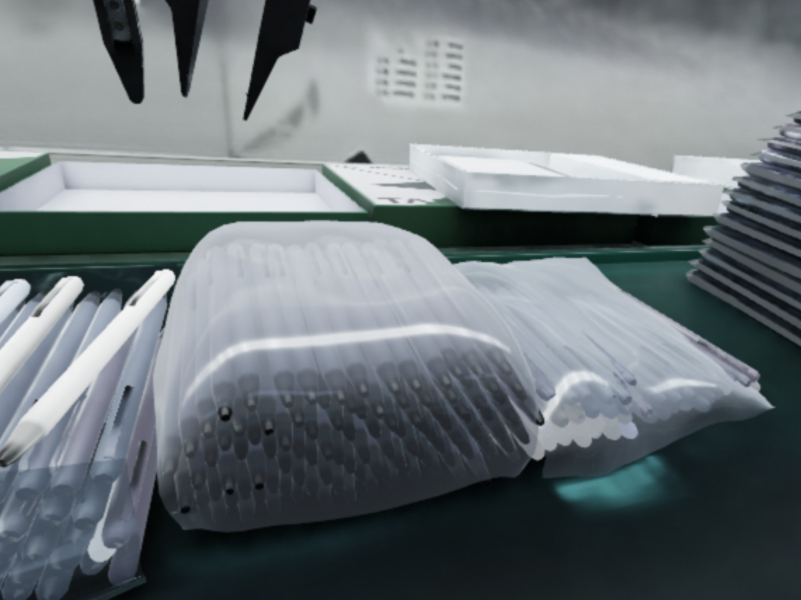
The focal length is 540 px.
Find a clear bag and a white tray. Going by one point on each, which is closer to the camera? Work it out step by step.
Clear bag: at (272, 346), depth ≈ 17.2 cm
White tray: at (654, 184), depth ≈ 49.6 cm
Comparison: 17.2 < 49.6
Answer: clear bag
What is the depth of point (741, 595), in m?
0.190
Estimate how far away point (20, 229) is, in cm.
36.4
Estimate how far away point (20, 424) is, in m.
0.152
